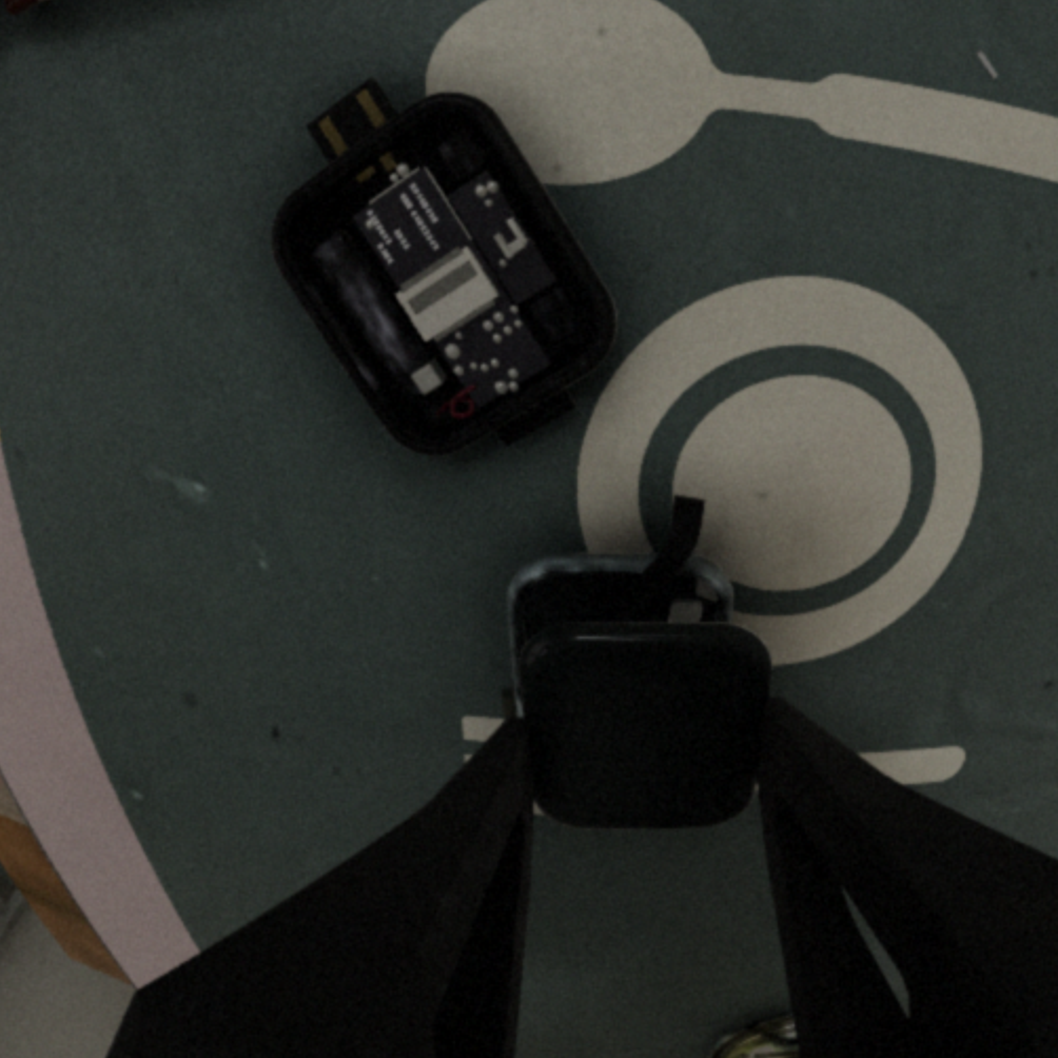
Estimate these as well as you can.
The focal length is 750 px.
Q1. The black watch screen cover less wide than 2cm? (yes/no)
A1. no

